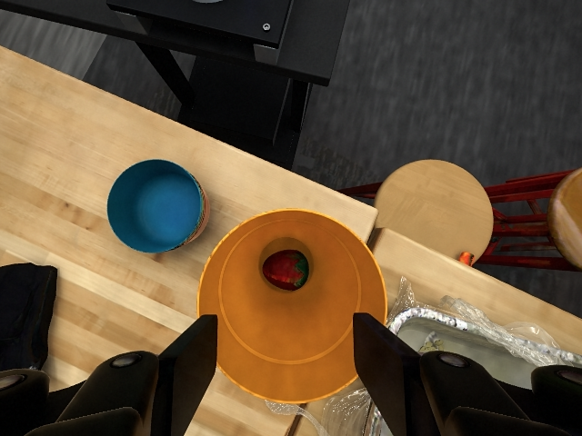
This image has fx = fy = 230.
the blue plastic bowl at (142,193) forward offset from fingertips along the tool axis ... 224 millimeters
approach-axis distance from fingertips to the cling film at (522,346) ... 164 millimeters
jaw tip to the spot at pixel (192,289) distance ... 288 millimeters
L/R of the spot at pixel (36,331) w.r.t. gripper ... Left
